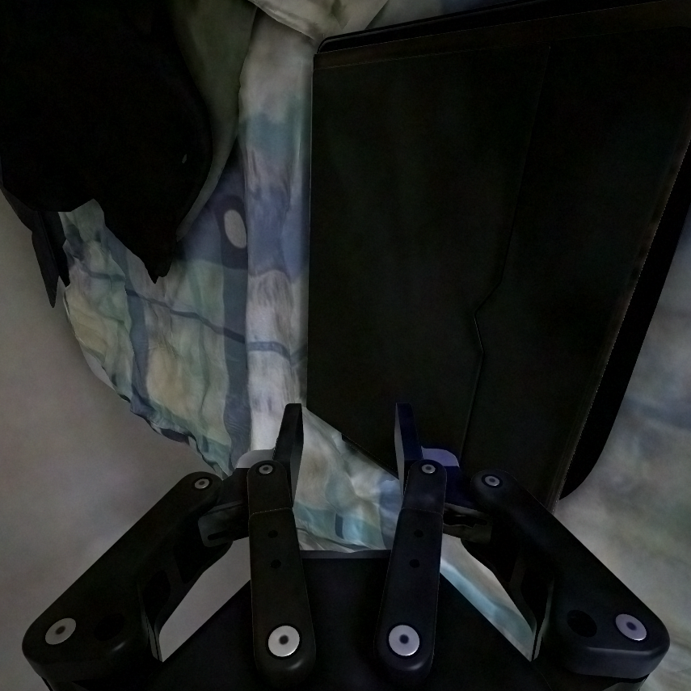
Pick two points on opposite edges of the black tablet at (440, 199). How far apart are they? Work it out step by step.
Actual size ≈ 22.5 cm
Endpoints: (310, 173), (677, 247)
Size in pixels = √((677 − 310)² + (247 − 173)²) = 374 px
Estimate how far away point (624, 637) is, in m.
0.088
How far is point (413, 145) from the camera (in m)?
0.243
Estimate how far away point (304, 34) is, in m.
0.294
